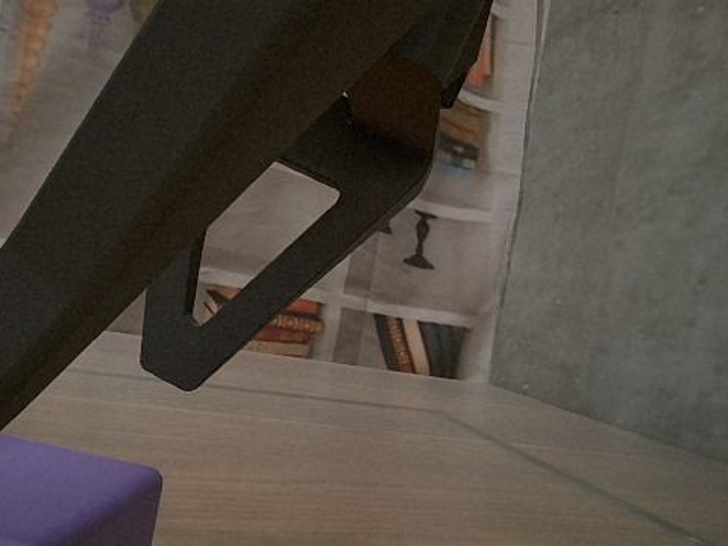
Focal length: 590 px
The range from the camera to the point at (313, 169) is 13.9 cm.
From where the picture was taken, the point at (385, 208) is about 13.7 cm away.
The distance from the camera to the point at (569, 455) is 41.9 cm.
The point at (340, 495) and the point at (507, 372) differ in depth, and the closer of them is the point at (340, 495).
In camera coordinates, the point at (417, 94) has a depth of 10.0 cm.
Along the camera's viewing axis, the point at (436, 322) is 81.2 cm out.
